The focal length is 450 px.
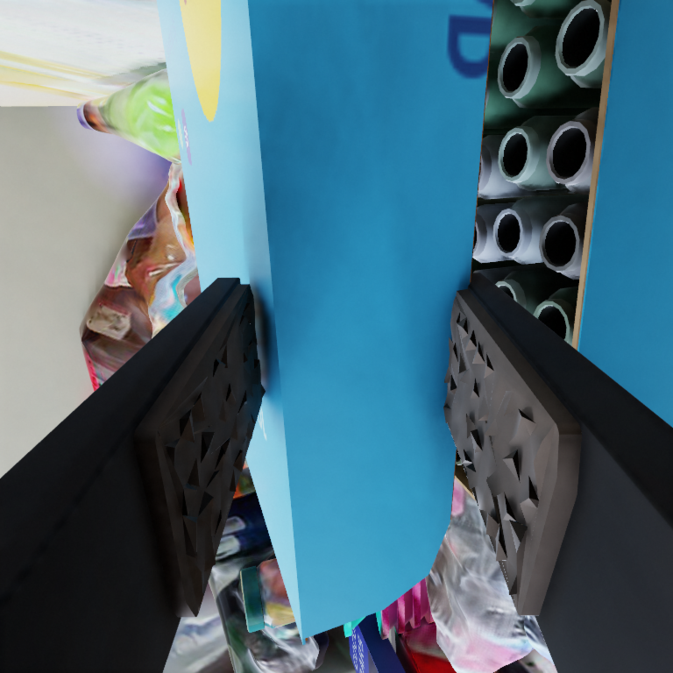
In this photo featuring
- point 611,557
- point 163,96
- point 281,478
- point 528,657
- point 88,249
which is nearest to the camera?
point 611,557

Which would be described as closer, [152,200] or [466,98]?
[466,98]

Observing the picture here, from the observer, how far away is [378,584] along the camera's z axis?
9.5 cm

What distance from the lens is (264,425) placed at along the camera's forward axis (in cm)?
9.8

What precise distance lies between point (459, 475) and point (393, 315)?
10.2 centimetres

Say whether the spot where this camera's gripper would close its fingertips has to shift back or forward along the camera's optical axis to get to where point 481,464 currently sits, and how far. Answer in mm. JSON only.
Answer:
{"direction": "back", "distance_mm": 25}

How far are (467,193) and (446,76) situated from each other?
16 millimetres

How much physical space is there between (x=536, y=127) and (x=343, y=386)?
0.249 ft

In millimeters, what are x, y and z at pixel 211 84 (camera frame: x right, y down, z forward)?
(-24, -49, 87)

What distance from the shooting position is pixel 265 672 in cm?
70.1

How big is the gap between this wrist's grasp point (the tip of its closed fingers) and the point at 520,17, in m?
0.092

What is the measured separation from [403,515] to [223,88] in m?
0.085

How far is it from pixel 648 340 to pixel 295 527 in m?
0.084

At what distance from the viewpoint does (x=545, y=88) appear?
3.91 inches

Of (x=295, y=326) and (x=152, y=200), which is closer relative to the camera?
(x=295, y=326)

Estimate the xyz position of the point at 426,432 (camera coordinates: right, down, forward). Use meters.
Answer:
(0.016, 0.018, 0.082)

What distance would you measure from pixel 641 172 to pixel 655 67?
0.017 metres

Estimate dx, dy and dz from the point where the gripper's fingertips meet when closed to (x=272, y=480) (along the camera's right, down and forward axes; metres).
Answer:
(-0.017, 0.031, 0.016)

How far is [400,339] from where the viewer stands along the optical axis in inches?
2.88

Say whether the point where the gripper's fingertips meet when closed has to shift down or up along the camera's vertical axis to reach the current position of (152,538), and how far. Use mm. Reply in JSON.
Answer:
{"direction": "down", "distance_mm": 18}

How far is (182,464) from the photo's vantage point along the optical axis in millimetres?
45

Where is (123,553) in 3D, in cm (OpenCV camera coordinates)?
(-1.8, 1.8, 3.7)

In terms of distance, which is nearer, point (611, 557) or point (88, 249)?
point (611, 557)

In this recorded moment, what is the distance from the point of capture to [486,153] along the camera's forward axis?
0.385ft

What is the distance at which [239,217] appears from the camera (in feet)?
0.270

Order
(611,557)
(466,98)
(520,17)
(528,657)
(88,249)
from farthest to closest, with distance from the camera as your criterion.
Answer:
(88,249) > (528,657) > (520,17) > (466,98) > (611,557)

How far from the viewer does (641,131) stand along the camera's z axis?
82mm
